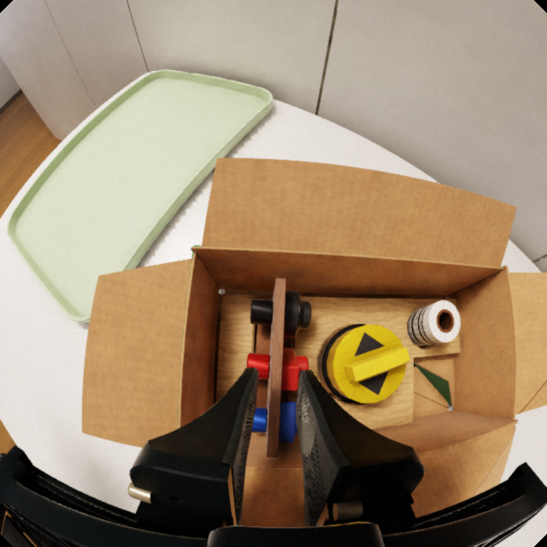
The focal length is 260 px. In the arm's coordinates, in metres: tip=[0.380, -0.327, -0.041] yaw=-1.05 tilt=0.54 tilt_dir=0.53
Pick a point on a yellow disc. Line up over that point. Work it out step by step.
Yellow disc: pixel (353, 361)
Spot straight below the gripper: (275, 379)
Gap right in the image ≈ 0.052 m
Gap up in the image ≈ 0.010 m
Image right, in the arm's axes = (cos(yaw), sin(yaw)) = (cos(-1.05), sin(-1.05)) = (0.498, -0.867)
Image up, in the arm's axes = (-sin(yaw), cos(yaw)) = (0.867, 0.498)
Move = gap right × image right + gap up × image up = 0.052 × (0.498, -0.867) + 0.010 × (0.867, 0.498) = (0.035, -0.040) m
Target = tip + move = (0.380, -0.327) + (0.035, -0.040) = (0.415, -0.367) m
Length of the move = √(0.035² + (-0.040)²) = 0.053 m
Lined up before the move (within 0.02 m)? 0.053 ≥ 0.02, so no
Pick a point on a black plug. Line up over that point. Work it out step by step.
Black plug: pixel (261, 308)
Spot straight below the gripper: (275, 379)
Gap right in the image ≈ -0.011 m
Gap up in the image ≈ 0.045 m
Image right, in the arm's axes = (cos(yaw), sin(yaw)) = (cos(-1.05), sin(-1.05)) = (0.498, -0.867)
Image up, in the arm's axes = (-sin(yaw), cos(yaw)) = (0.867, 0.498)
Move = gap right × image right + gap up × image up = -0.011 × (0.498, -0.867) + 0.045 × (0.867, 0.498) = (0.034, 0.032) m
Target = tip + move = (0.380, -0.327) + (0.034, 0.032) = (0.414, -0.295) m
Length of the move = √(0.034² + 0.032²) = 0.047 m
Lined up before the move (within 0.02 m)? 0.047 ≥ 0.02, so no
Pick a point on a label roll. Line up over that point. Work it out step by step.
Label roll: pixel (442, 317)
Spot straight below the gripper: (275, 379)
Gap right in the image ≈ 0.138 m
Gap up in the image ≈ 0.044 m
Image right, in the arm's axes = (cos(yaw), sin(yaw)) = (cos(-1.05), sin(-1.05)) = (0.498, -0.867)
Image up, in the arm's axes = (-sin(yaw), cos(yaw)) = (0.867, 0.498)
Move = gap right × image right + gap up × image up = 0.138 × (0.498, -0.867) + 0.044 × (0.867, 0.498) = (0.107, -0.098) m
Target = tip + move = (0.380, -0.327) + (0.107, -0.098) = (0.487, -0.425) m
Length of the move = √(0.107² + (-0.098)²) = 0.145 m
Lined up before the move (within 0.02 m)? 0.145 ≥ 0.02, so no
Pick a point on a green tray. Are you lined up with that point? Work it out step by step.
Green tray: pixel (182, 120)
Spot straight below the gripper: (275, 379)
Gap right in the image ≈ -0.145 m
Gap up in the image ≈ 0.304 m
Image right, in the arm's axes = (cos(yaw), sin(yaw)) = (cos(-1.05), sin(-1.05)) = (0.498, -0.867)
Image up, in the arm's axes = (-sin(yaw), cos(yaw)) = (0.867, 0.498)
Move = gap right × image right + gap up × image up = -0.145 × (0.498, -0.867) + 0.304 × (0.867, 0.498) = (0.191, 0.277) m
Target = tip + move = (0.380, -0.327) + (0.191, 0.277) = (0.571, -0.050) m
Length of the move = √(0.191² + 0.277²) = 0.336 m
Lined up (within 0.02 m)? 0.336 ≥ 0.02, so no
